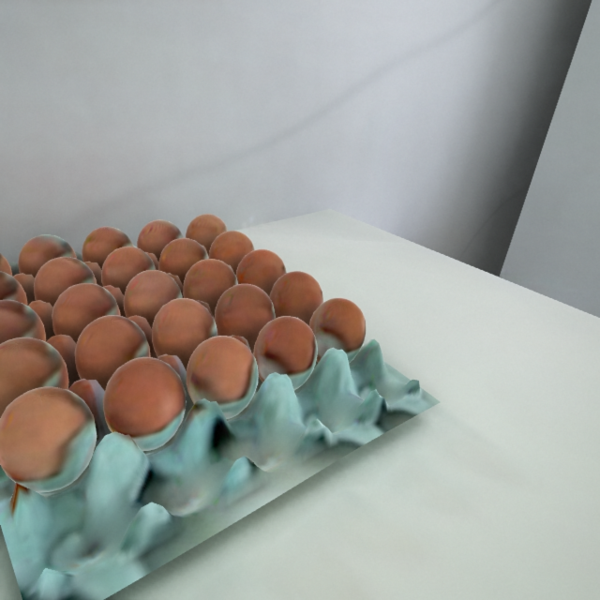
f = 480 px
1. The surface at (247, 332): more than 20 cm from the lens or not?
yes
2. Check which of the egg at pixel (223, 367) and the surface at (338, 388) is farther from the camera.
the surface at (338, 388)
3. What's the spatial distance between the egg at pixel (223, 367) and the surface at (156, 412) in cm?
4.5 cm
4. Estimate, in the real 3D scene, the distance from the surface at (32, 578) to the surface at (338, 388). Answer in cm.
19.3 cm
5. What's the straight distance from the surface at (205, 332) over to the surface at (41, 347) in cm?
9.5 cm
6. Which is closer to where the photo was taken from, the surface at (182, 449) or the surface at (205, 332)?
the surface at (182, 449)
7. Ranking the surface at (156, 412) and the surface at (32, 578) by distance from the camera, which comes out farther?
the surface at (156, 412)
